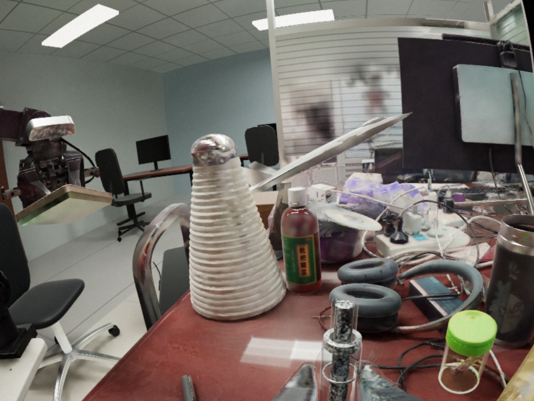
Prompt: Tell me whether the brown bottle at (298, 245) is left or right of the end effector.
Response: left

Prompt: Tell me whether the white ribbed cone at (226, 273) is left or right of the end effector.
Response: left

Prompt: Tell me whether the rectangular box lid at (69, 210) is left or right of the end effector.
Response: left

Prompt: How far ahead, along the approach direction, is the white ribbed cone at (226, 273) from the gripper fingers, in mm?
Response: 332 mm

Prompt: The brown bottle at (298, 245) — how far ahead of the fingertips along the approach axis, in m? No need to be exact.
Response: 0.38 m

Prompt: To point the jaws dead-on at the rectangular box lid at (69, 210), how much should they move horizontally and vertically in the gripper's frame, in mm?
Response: left by 300 mm; up by 47 mm

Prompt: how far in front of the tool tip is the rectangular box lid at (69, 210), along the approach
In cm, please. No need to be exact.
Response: 22 cm

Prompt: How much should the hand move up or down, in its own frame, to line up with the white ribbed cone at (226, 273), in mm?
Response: down by 47 mm

